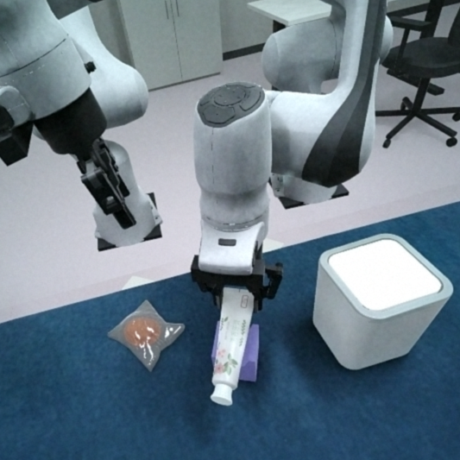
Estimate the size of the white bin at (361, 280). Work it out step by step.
Actual size ≈ 20.7 cm
Edges: (327, 345), (413, 248)
Size in the image = √((413 − 327)² + (345 − 248)²) = 130 px
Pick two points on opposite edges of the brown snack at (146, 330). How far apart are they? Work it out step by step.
Actual size ≈ 10.1 cm
Edges: (128, 315), (165, 347)
Size in the image = √((165 − 128)² + (347 − 315)²) = 49 px
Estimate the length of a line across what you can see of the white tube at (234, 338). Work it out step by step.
Actual size ≈ 4.4 cm
Edges: (218, 337), (246, 340)
Size in the image = √((246 − 218)² + (340 − 337)²) = 28 px
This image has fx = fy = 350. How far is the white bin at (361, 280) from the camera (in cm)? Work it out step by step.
Distance = focal length × actual size / size in the image = 350 × 20.7 / 130 = 55.7 cm
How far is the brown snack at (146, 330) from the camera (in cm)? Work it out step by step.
Distance = focal length × actual size / size in the image = 350 × 10.1 / 49 = 72.1 cm
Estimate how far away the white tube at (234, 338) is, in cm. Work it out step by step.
Distance = focal length × actual size / size in the image = 350 × 4.4 / 28 = 55.0 cm
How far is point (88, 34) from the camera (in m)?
0.665
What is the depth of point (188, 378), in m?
0.631
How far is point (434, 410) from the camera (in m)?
0.535
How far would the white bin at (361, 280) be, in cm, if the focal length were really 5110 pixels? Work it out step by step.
Distance = focal length × actual size / size in the image = 5110 × 20.7 / 130 = 813.7 cm
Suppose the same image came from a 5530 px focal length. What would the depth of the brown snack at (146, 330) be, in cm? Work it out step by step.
Distance = focal length × actual size / size in the image = 5530 × 10.1 / 49 = 1139.9 cm
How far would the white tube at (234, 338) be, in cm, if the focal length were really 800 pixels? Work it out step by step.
Distance = focal length × actual size / size in the image = 800 × 4.4 / 28 = 125.7 cm
